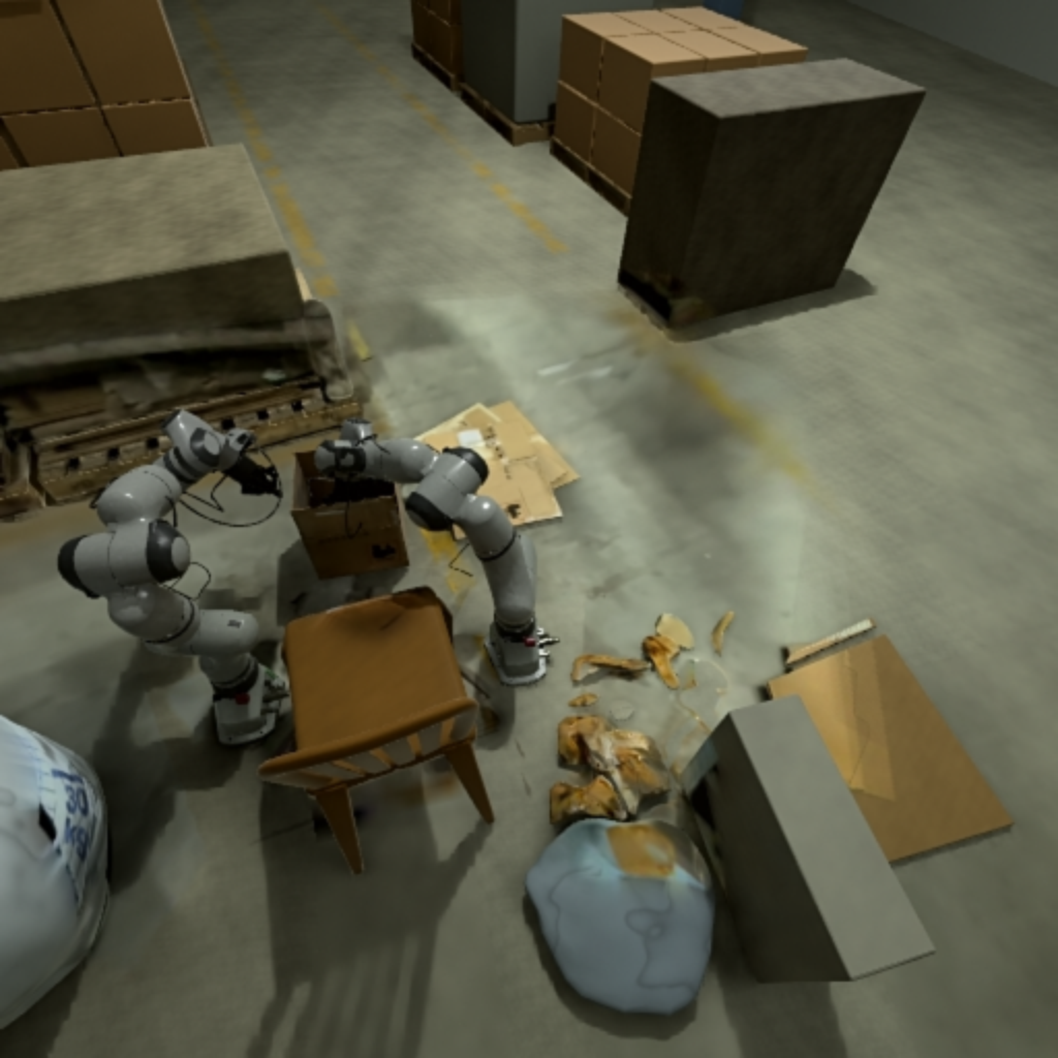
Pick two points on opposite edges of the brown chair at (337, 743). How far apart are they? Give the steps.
Physical size ≈ 31.7 cm
Edges: (258, 767), (477, 701)
Size in the image = √((477 − 258)² + (767 − 701)²) = 229 px
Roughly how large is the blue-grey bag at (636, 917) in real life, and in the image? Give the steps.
Physical size ≈ 39.1 cm
Edges: (537, 917), (712, 917)
Size in the image = 712 − 537 = 175 px
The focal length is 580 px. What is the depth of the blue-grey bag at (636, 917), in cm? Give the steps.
Depth = focal length × physical size ÷ size in the image = 580 × 39.1 ÷ 175 = 129.6 cm
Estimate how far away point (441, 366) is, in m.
2.63
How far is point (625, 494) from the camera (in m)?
2.19
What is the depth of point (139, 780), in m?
1.51
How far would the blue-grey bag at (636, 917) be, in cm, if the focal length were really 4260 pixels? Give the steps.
Depth = focal length × physical size ÷ size in the image = 4260 × 39.1 ÷ 175 = 951.8 cm
